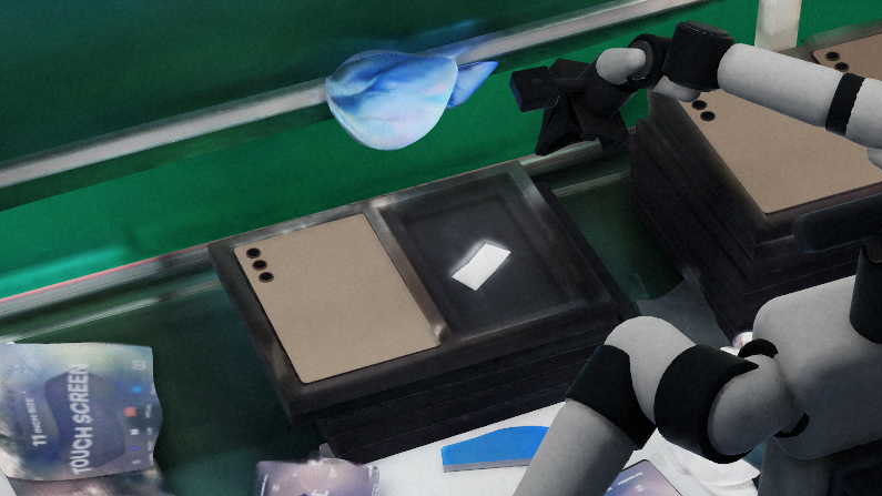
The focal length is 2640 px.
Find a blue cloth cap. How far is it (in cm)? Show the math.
Location: (389, 88)
Edge pixels: (403, 147), (413, 54)
Size in the image = √((413 − 403)² + (147 − 54)²) = 94 px
Physical size ≈ 10.9 cm
Distance from the camera = focal length × physical size ÷ size in the image = 2640 × 10.9 ÷ 94 = 306.1 cm
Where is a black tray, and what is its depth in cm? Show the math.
Location: (492, 267)
Edge pixels: (246, 331), (571, 237)
Size in the image = √((571 − 246)² + (331 − 237)²) = 338 px
Physical size ≈ 40.7 cm
Distance from the camera = focal length × physical size ÷ size in the image = 2640 × 40.7 ÷ 338 = 317.9 cm
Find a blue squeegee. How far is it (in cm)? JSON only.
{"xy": [489, 448], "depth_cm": 305.5}
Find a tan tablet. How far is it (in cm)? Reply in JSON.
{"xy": [346, 283], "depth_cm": 308.8}
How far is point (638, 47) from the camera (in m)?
2.773
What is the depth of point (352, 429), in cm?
301.0
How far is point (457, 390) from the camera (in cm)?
303.3
